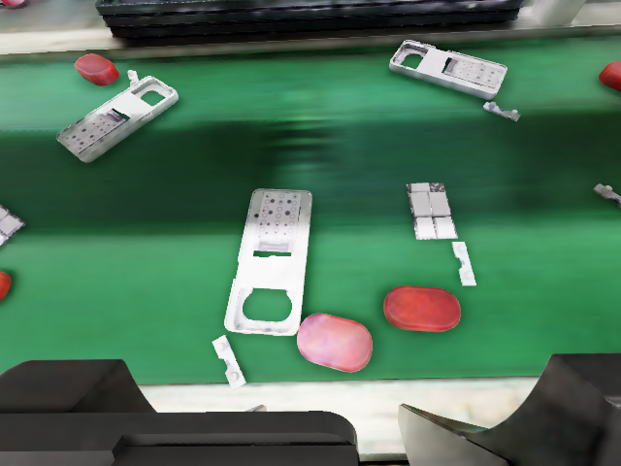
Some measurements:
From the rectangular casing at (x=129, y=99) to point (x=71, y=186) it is 5.1 in.
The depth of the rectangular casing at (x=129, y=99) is 14.4 in.
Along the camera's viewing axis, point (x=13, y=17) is 18.4 in out.
